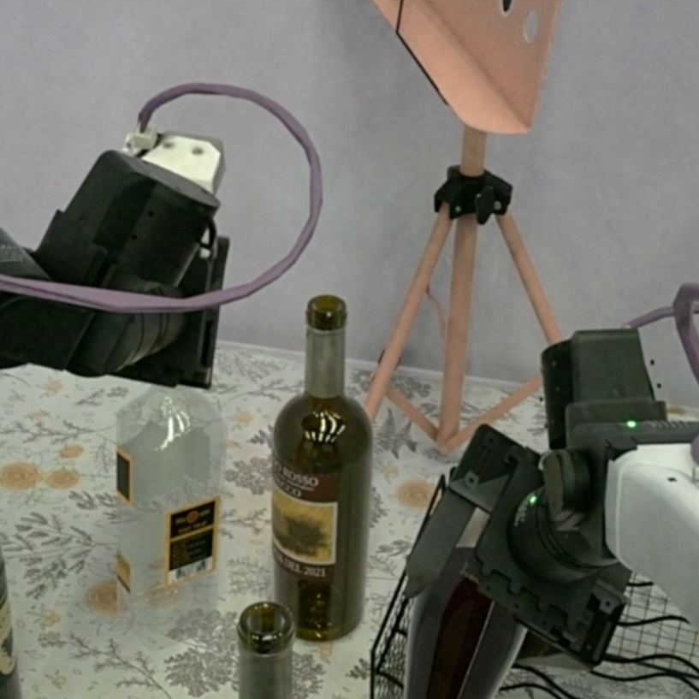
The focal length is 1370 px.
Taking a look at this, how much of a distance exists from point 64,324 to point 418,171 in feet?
2.08

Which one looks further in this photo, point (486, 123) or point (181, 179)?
point (486, 123)

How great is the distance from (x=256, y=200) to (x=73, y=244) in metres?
0.61

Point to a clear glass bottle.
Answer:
(179, 588)

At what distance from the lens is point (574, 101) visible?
1.22 meters

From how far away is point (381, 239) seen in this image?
133.8 cm

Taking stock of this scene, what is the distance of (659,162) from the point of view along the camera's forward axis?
1.24 m

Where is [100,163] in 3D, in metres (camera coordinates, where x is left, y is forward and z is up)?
(0.135, 0.739, 0.101)

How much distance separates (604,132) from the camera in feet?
4.04

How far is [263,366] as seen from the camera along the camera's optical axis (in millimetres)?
1387

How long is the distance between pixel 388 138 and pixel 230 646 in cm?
49.4

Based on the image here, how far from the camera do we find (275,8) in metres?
1.23

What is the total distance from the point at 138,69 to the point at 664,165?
496 millimetres

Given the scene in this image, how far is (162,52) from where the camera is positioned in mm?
1275

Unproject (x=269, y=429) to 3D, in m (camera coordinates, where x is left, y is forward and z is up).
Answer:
(0.076, 1.300, -0.076)

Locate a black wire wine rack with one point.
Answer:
(375,672)

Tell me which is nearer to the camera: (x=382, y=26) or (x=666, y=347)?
(x=382, y=26)

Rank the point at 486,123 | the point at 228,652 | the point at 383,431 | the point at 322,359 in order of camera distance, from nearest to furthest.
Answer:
the point at 486,123 → the point at 322,359 → the point at 228,652 → the point at 383,431

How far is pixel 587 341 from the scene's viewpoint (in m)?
0.75
